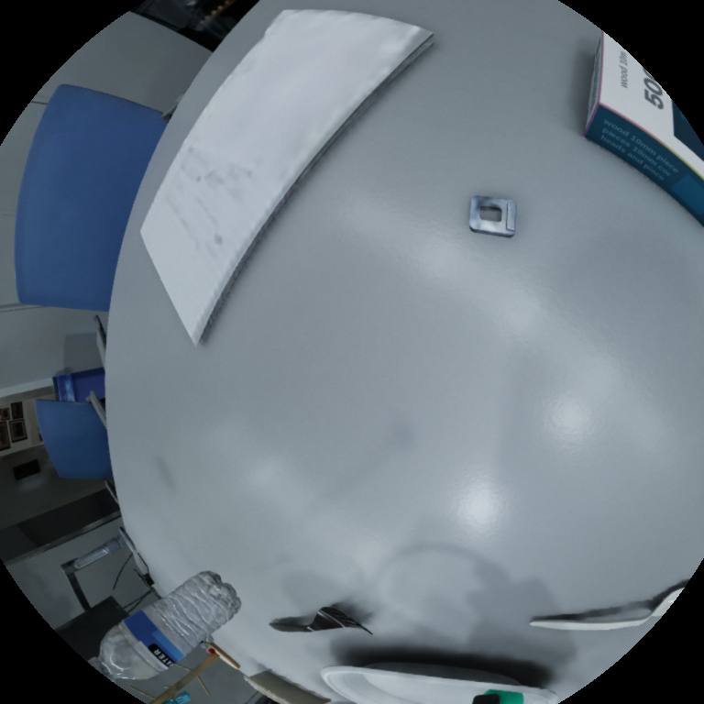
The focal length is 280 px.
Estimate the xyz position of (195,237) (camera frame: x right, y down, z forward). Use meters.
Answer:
(-0.093, -0.068, 0.140)

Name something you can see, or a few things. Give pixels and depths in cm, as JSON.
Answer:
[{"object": "clear plastic water bottle", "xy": [198, 621], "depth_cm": 15.1}, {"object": "black plastic fork", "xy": [341, 621], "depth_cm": 14.4}, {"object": "white rectangular sheet", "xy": [357, 54], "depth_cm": 8.2}, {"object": "small metal hardware", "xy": [498, 227], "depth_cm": 7.9}]

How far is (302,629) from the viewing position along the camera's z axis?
0.502 feet

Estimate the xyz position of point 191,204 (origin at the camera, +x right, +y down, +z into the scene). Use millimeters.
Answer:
(-102, -93, 141)

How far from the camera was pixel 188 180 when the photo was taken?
0.14 meters

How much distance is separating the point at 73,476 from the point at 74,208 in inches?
42.58

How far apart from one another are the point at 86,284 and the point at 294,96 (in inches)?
23.26

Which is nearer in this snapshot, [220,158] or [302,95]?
[302,95]

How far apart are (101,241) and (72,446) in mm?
854

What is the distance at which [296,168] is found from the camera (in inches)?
4.11

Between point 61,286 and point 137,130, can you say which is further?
point 61,286

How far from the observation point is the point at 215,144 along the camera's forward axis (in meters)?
0.13

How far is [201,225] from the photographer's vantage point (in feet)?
0.45

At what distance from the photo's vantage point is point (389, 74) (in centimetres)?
7.9

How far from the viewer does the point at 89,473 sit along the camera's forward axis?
28.33 inches

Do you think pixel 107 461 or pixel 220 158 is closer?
pixel 220 158

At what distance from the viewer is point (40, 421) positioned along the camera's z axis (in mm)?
499

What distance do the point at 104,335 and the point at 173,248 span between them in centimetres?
51.6
